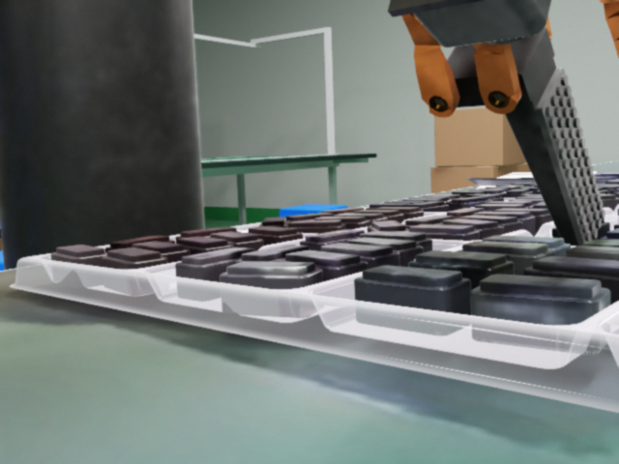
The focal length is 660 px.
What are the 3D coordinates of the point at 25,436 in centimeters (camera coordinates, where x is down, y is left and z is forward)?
(3.8, 5.3, 12.4)

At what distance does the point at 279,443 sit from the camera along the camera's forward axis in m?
0.12

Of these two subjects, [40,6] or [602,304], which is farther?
[40,6]

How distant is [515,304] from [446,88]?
77 millimetres

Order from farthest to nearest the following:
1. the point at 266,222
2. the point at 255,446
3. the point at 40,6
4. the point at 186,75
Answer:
the point at 186,75 → the point at 40,6 → the point at 266,222 → the point at 255,446

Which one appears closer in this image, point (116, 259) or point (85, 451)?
point (85, 451)

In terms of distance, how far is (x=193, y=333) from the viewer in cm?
19.0

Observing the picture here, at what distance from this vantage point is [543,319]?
13.7 cm

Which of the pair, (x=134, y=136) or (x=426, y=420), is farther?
(x=134, y=136)

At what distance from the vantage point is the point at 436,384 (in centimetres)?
14.3

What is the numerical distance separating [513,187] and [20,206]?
1.169 feet

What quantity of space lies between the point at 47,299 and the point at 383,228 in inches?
5.16

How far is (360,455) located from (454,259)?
0.08 meters

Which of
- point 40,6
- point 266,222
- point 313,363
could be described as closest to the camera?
point 313,363

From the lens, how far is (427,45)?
0.611 feet

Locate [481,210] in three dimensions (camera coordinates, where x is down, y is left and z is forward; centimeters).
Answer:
(-1.1, -8.4, 32.6)

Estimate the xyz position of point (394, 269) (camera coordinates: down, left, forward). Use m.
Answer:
(0.009, -0.021, 0.168)

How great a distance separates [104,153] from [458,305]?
35.6cm

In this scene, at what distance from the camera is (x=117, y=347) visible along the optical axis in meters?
0.18

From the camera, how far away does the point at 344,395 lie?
138mm

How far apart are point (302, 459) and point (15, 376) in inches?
3.30

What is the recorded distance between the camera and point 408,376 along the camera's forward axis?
0.15 meters

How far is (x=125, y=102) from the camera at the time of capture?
459 millimetres
